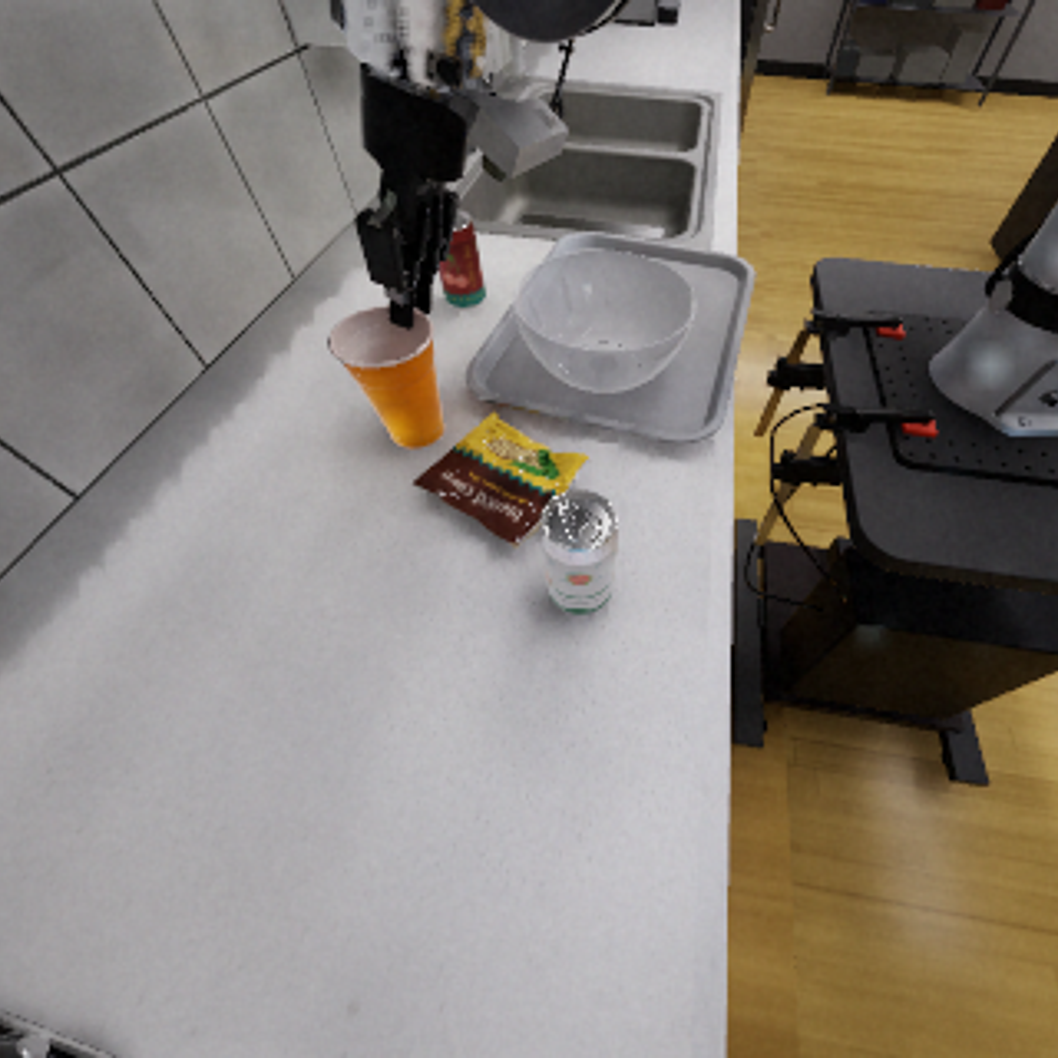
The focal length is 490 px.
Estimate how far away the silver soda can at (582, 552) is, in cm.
34.4
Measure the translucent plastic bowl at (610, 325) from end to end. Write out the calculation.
True size: about 19.8 cm
Opposite edges: (519, 322), (690, 322)
Size in pixels = 690 - 519 = 171 px
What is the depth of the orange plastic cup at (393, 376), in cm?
45.3
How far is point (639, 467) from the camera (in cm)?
51.5
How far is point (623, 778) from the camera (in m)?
0.347
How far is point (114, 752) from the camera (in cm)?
34.9
